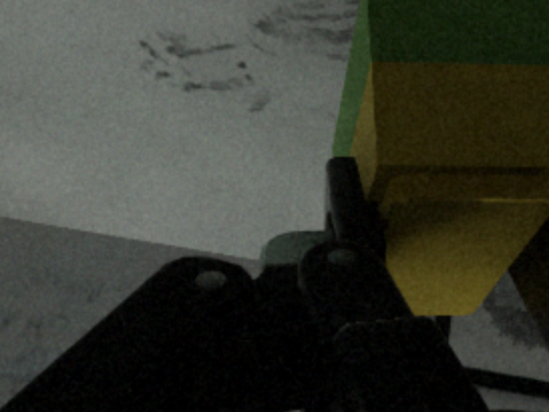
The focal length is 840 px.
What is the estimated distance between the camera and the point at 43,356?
1.24 metres

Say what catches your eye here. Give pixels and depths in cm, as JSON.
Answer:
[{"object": "green block", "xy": [511, 23], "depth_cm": 14.0}]

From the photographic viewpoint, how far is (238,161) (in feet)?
1.10

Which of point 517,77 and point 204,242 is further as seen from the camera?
point 204,242

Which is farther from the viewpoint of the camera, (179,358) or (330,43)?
(330,43)

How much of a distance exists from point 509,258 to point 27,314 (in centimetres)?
119.5

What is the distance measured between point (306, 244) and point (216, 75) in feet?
0.51

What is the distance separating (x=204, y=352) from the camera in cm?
10.5

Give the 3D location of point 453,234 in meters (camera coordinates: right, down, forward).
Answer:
(0.030, 0.005, 0.141)

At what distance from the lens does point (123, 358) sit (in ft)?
0.32

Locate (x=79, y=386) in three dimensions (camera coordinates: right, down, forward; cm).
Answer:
(-2.1, 1.9, 9.1)

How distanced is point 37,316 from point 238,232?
931 mm

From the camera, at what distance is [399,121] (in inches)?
5.17

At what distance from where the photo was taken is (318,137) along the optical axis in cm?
30.4

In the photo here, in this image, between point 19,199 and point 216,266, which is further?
point 19,199

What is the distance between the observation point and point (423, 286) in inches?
6.48

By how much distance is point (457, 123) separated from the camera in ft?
0.43

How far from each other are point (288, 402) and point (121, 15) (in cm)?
17.1
